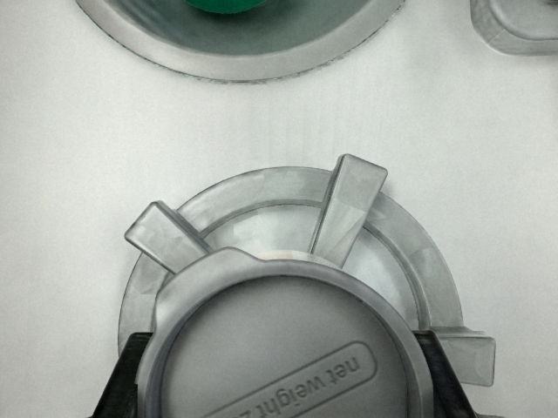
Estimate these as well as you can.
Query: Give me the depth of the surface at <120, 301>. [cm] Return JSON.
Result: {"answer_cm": 19.8}
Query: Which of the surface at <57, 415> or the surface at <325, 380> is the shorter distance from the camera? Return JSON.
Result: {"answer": "surface at <325, 380>"}
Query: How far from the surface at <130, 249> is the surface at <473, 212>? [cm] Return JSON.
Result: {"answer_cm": 13.9}
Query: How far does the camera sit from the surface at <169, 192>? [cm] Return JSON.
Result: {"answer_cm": 19.9}
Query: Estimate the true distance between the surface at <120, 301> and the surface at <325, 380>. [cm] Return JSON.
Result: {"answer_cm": 11.1}
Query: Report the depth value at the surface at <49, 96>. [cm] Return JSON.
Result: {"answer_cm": 20.0}
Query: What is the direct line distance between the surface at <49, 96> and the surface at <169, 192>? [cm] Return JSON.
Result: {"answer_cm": 6.3}
